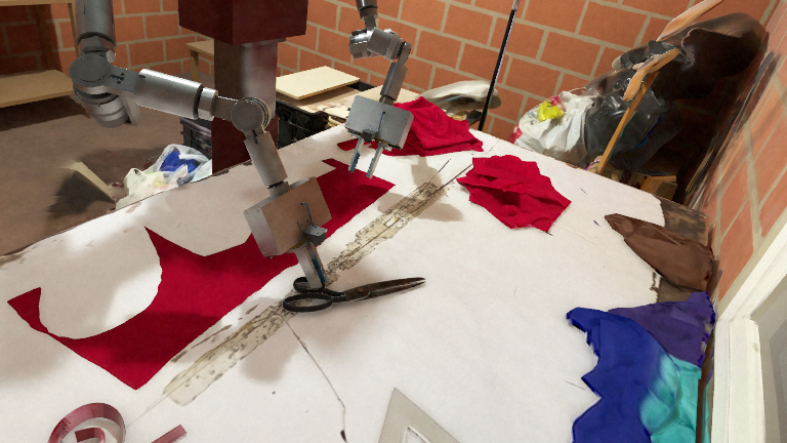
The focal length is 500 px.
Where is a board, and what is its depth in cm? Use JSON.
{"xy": [296, 87], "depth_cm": 230.6}
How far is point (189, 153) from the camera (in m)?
2.393
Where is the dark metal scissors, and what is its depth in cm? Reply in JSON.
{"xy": [389, 287], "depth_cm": 90.9}
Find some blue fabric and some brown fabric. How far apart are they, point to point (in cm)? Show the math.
Blue fabric: pixel (646, 398), depth: about 74.6 cm
Brown fabric: pixel (677, 268), depth: about 109.1 cm
Gap across the image: about 29.5 cm
Depth gap = 109.1 - 74.6 = 34.5 cm
Distance = sqrt(gap across the image^2 + depth gap^2) = sqrt(29.5^2 + 34.5^2) = 45.4 cm
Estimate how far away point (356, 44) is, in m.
1.373
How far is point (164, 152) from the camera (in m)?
2.359
